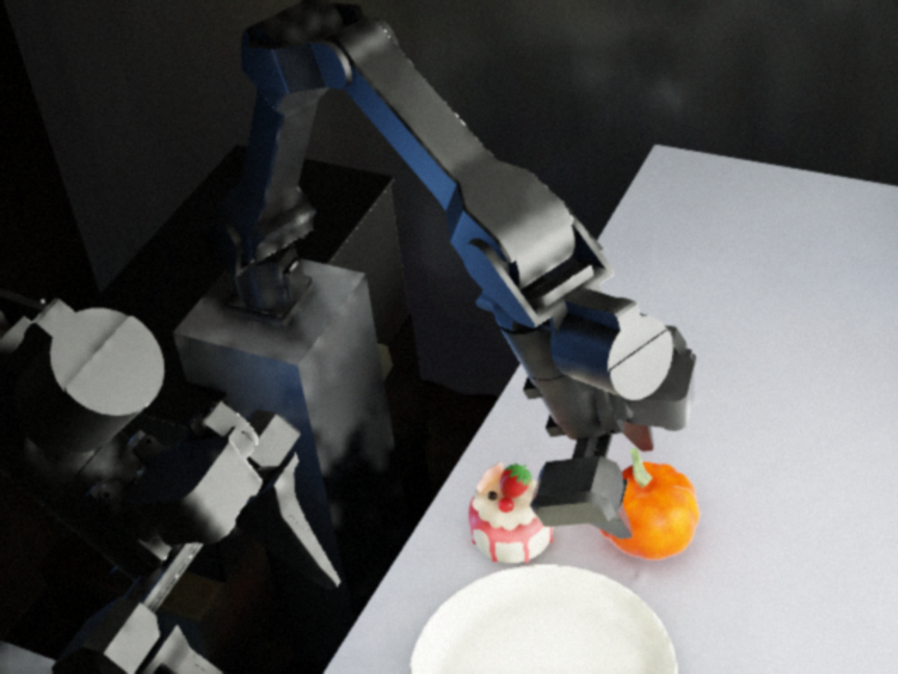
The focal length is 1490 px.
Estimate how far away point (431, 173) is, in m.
1.039
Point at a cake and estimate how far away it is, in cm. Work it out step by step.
Location: (507, 501)
Endpoints: (489, 467), (521, 561)
Span in the image = √((521 − 489)² + (561 − 467)²) = 99 px
True span ≈ 7.9 cm
Distance = focal length × true span / span in the image = 1490 × 7.9 / 99 = 118.9 cm
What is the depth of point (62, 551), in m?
1.618
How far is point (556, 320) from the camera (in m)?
1.006
